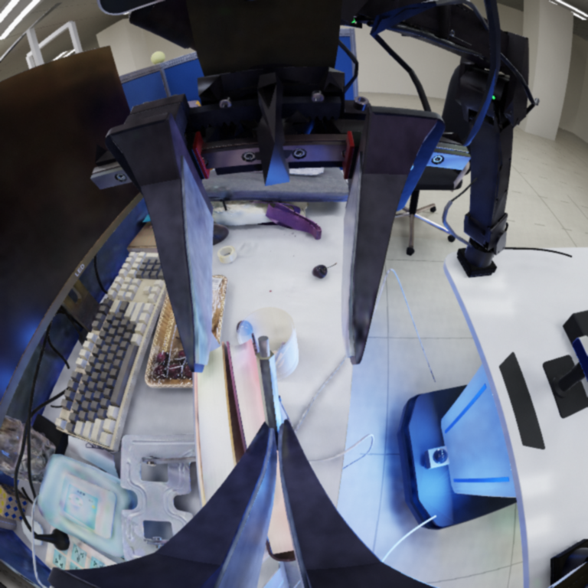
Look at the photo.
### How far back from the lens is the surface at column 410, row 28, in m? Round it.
The camera is 0.13 m from the surface at column 410, row 28.

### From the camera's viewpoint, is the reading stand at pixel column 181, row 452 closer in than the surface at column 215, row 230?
yes

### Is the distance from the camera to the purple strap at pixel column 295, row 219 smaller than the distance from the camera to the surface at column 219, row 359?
no

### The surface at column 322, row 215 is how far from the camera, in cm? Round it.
The surface at column 322, row 215 sits about 70 cm away.

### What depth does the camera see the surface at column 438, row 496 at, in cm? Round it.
69 cm or so.

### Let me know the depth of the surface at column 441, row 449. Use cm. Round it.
I'd estimate 76 cm.

